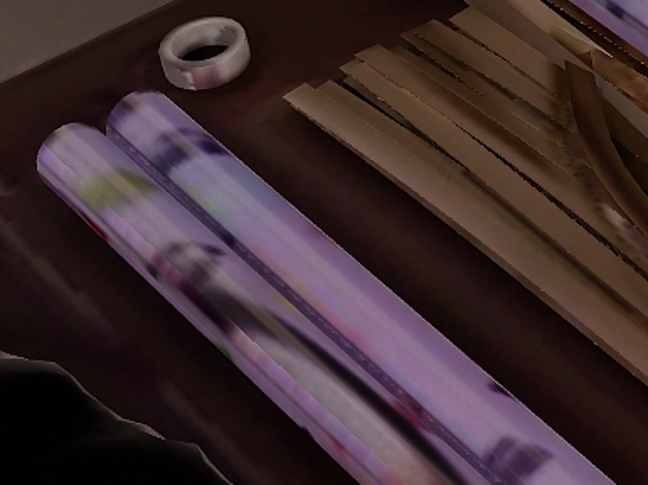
grip width for the small tape roll seen at (182, 42): 3.4 centimeters
